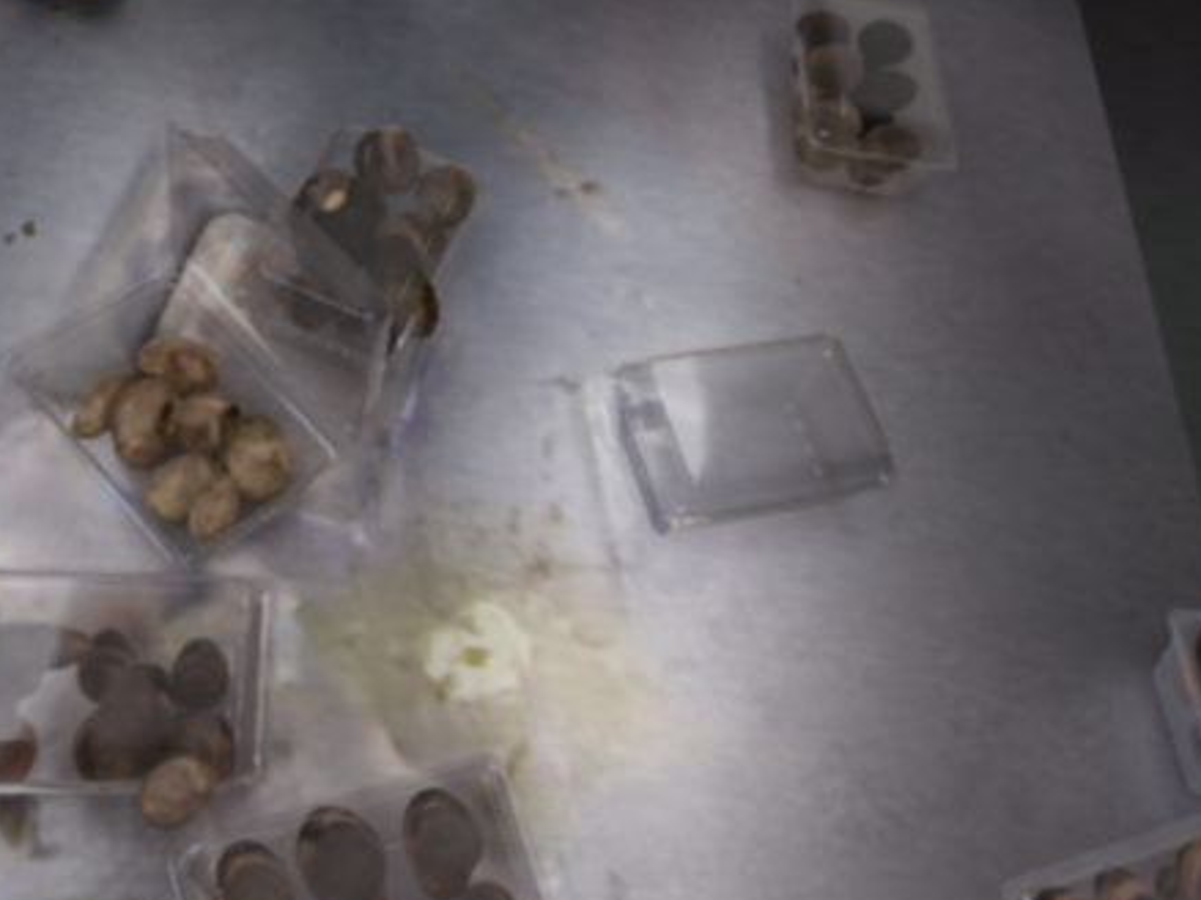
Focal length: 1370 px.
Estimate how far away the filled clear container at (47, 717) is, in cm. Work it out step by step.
Real size ≈ 10.6 cm
Edges: (82, 795), (93, 568)
Size in the image = sqrt((93 - 82)^2 + (795 - 568)^2) = 227 px
Distance = focal length * real size / size in the image = 1370 * 10.6 / 227 = 64.0 cm
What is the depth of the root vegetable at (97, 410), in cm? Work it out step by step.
Real size ≈ 4.1 cm
Edges: (83, 438), (116, 373)
Size in the image = sqrt((116 - 83)^2 + (438 - 373)^2) = 73 px
Distance = focal length * real size / size in the image = 1370 * 4.1 / 73 = 76.9 cm
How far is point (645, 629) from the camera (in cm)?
79.7
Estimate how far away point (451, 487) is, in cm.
81.7
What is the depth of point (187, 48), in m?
0.950
